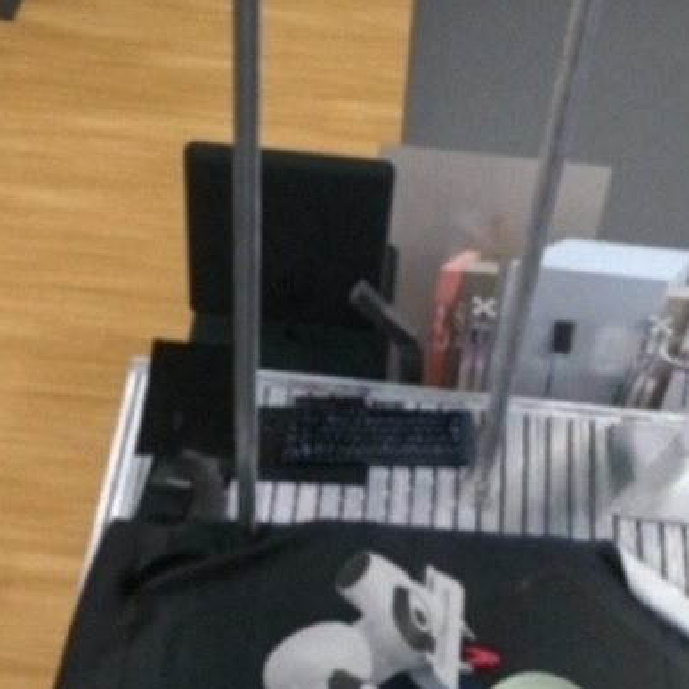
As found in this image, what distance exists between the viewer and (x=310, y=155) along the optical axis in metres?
2.898

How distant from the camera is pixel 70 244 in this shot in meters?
4.052

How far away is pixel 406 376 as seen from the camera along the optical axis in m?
3.064

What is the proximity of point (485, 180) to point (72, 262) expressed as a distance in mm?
1185

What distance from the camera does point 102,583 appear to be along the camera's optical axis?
253.2cm

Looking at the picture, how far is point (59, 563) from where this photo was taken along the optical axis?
3418mm

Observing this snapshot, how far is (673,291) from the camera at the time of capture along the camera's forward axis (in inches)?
118.77

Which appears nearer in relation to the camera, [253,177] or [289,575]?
[253,177]

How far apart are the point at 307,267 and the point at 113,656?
38.35 inches

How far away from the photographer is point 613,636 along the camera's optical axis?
8.290 feet

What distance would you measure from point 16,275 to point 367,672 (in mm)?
2208

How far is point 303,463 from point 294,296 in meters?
0.559

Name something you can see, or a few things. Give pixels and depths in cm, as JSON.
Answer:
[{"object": "black keyboard", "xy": [449, 429], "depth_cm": 276.3}, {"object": "monitor", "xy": [177, 419], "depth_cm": 256.3}]

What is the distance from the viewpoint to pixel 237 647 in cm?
247.2

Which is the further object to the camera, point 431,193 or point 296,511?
point 431,193

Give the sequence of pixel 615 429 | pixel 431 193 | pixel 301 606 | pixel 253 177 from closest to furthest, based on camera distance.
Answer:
pixel 253 177 < pixel 301 606 < pixel 615 429 < pixel 431 193

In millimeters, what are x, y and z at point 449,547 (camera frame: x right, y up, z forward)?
(181, -350, 2620)

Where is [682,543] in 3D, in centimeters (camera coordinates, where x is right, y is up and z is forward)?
(58.8, -34.7, 265.4)
